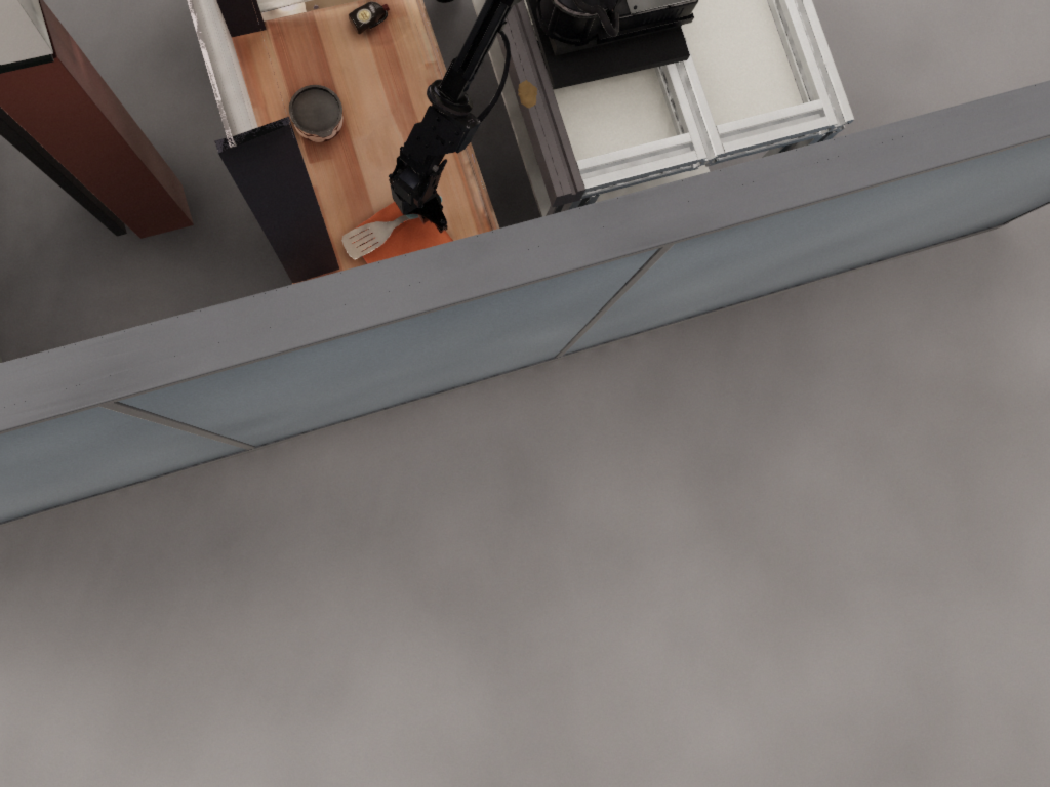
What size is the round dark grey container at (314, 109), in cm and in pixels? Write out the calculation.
Real span ≈ 7.1 cm
Opposite edges: (316, 85), (316, 142)
Span in the image = 142 - 85 = 57 px
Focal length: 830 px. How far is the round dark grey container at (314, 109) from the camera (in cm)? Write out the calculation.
Depth = focal length * real span / span in the image = 830 * 7.1 / 57 = 103.4 cm
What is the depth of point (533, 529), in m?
1.59
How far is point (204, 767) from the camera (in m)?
1.47
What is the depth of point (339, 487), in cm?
155.6
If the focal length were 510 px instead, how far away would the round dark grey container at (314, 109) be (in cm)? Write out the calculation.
Depth = focal length * real span / span in the image = 510 * 7.1 / 57 = 63.5 cm
